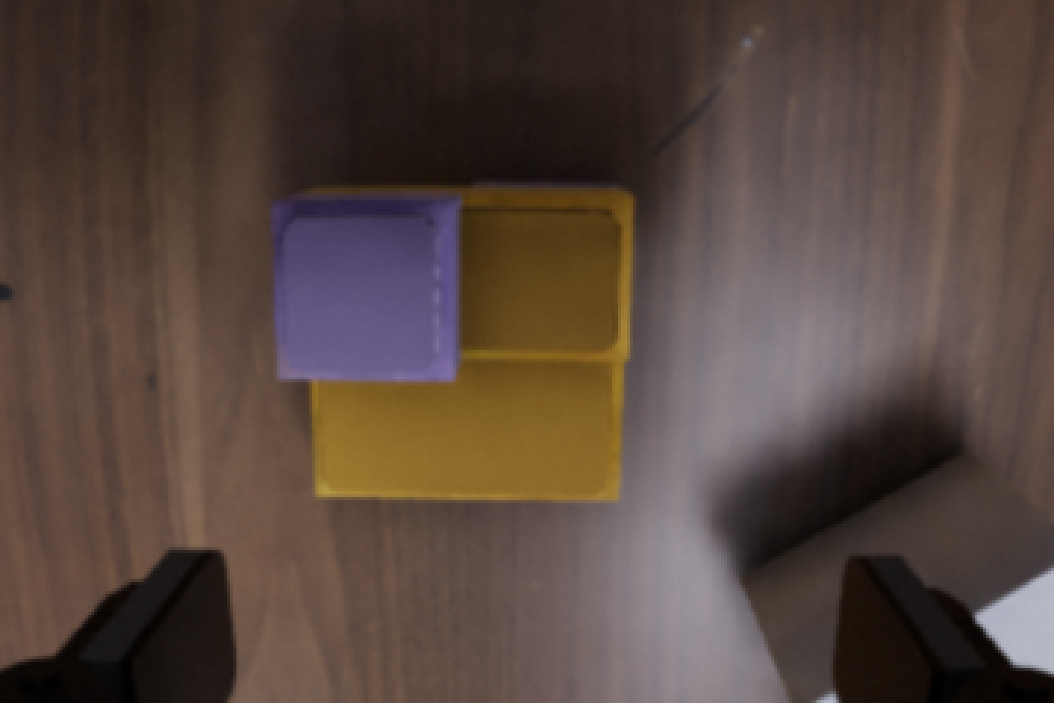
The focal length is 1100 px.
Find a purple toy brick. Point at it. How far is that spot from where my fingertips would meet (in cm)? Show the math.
Where the fingertips would meet: at (534, 602), depth ~ 15.5 cm
Purple toy brick: at (390, 272), depth ~ 18.2 cm
Forward = object depth - fingertip depth = 18.2 - 15.5 = 2.7 cm
Right of the fingertips ~ -2.5 cm
Down from the fingertips ~ -5.1 cm
Total distance = sqrt(forward**2 + right**2 + down**2) = sqrt(2.7**2 + (-2.5)**2 + (-5.1)**2) = 6.3 cm
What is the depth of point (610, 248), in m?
0.200
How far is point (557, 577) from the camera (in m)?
0.265
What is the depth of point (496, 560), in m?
0.264
